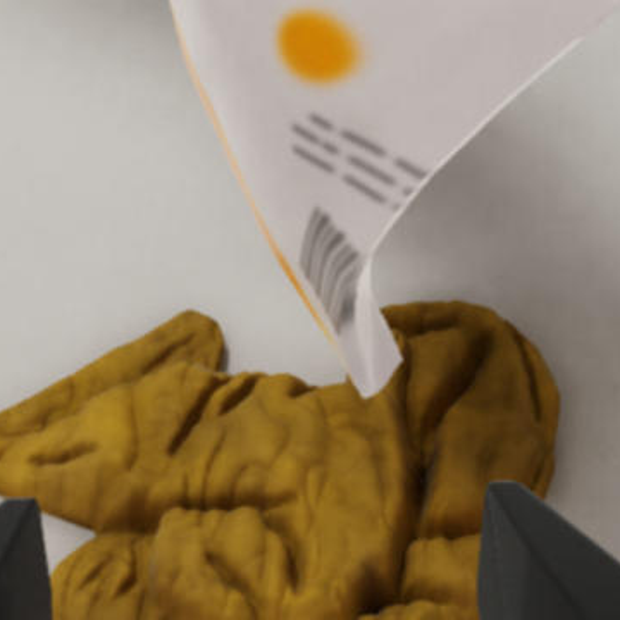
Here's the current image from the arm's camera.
To face point x=367, y=173 head-on, the hand should translate 1.4 cm to the right and 1.1 cm up.
The off-center distance of point x=438, y=364 from the gripper centerline is 5.1 cm to the right.
Point x=279, y=207 is located 7.3 cm from the end effector's fingertips.
Point x=367, y=173 lies ahead of the gripper tips, along the gripper axis, by 5.5 cm.
Only counting the approach direction, point x=438, y=364 is forward of the fingertip plane by 19.8 cm.
